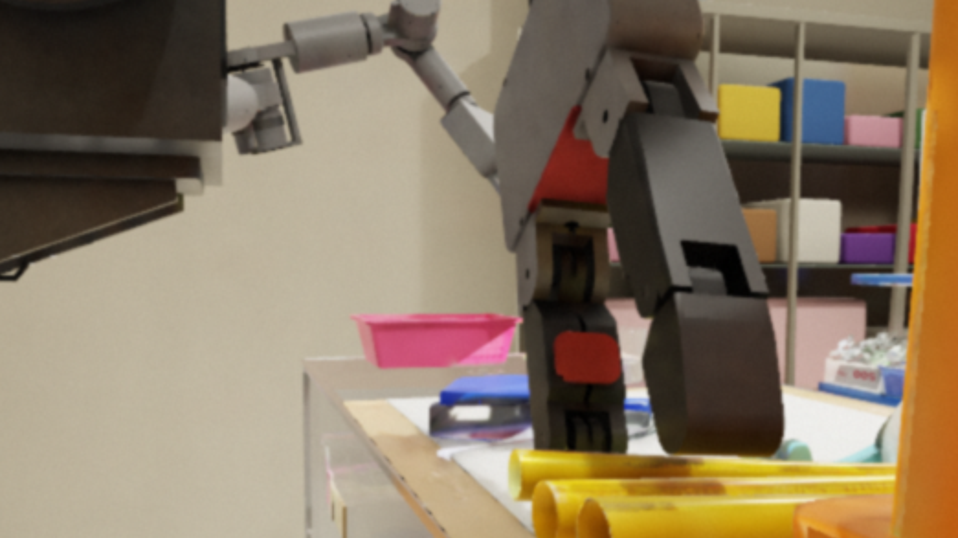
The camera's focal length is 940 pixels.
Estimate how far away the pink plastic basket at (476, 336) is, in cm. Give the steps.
Actual span ≈ 24.5 cm
Edges: (362, 341), (509, 341)
Apparent span = 509 − 362 = 147 px
Depth = focal length × actual span ÷ apparent span = 940 × 24.5 ÷ 147 = 156.7 cm
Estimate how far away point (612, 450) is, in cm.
46.7
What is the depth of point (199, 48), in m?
0.55
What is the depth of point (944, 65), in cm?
22.0
